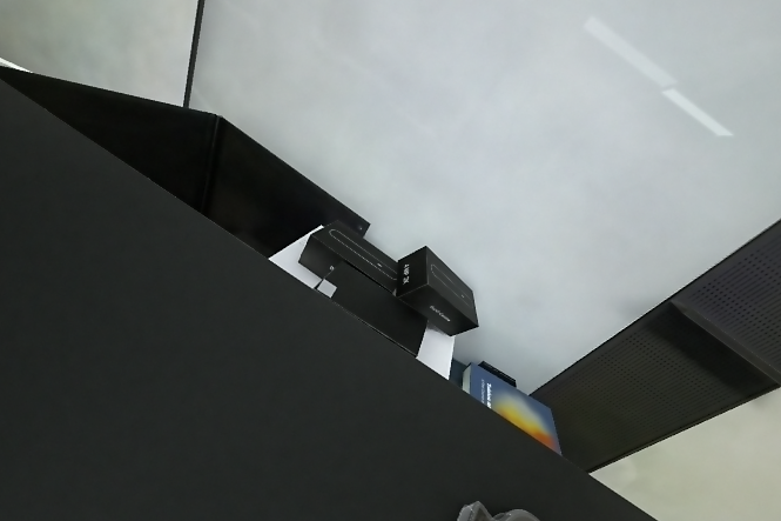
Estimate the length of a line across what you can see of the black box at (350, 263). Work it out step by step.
True size ≈ 19.2 cm
Endpoints: (310, 235), (392, 293)
Size in the image = sqrt((392 - 310)^2 + (293 - 235)^2) = 100 px
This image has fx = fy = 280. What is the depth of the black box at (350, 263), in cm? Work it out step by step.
Distance from the camera = focal length * true size / size in the image = 280 * 19.2 / 100 = 53.8 cm
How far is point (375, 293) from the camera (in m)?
0.513
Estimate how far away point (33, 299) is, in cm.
15.7
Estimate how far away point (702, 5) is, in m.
0.423
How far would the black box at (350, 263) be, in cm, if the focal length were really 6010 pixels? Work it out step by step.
Distance from the camera = focal length * true size / size in the image = 6010 * 19.2 / 100 = 1153.9 cm
